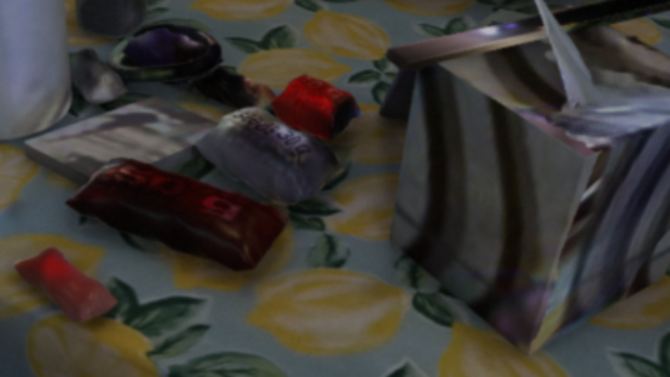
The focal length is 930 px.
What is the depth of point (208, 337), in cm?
49.0
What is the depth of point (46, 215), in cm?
56.4
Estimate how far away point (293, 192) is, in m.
0.559
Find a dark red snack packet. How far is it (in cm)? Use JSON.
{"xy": [167, 204], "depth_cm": 53.4}
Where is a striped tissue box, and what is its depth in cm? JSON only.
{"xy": [531, 186], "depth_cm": 44.9}
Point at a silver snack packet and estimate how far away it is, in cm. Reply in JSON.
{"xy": [299, 171], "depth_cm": 56.1}
